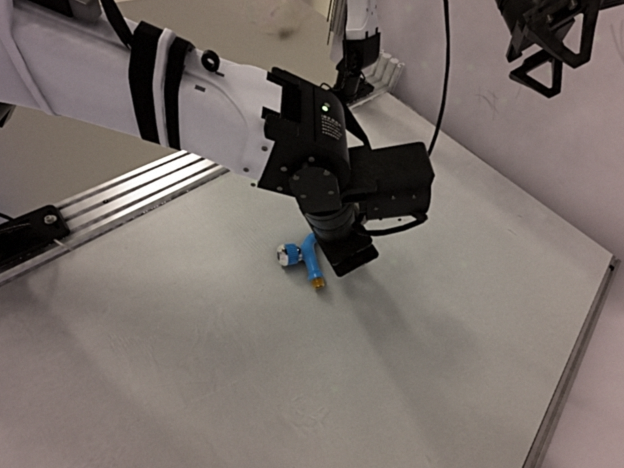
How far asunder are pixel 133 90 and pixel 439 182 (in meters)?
0.62

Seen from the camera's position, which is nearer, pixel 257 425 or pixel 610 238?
pixel 257 425

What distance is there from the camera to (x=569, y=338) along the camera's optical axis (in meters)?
0.44

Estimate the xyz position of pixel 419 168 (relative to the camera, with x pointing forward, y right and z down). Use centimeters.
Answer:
(19.8, 9.1, -5.5)

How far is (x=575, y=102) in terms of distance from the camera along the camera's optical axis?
0.48 m

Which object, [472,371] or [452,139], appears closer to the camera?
[472,371]

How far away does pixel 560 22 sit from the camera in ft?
0.99

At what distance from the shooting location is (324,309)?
0.41m

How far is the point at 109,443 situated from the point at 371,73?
1.02 metres

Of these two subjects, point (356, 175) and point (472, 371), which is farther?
point (472, 371)

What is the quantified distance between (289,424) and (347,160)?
364 millimetres

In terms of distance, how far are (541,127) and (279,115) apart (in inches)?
27.45

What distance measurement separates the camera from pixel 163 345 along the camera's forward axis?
1.160 feet

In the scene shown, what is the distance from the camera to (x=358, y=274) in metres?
0.45

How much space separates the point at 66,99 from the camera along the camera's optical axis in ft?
0.43

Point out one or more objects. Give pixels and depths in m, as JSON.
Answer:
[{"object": "blue water faucet", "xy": [296, 253], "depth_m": 0.413}]

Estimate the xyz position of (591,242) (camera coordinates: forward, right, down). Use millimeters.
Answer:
(563, 671, 19)

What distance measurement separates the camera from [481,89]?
594mm
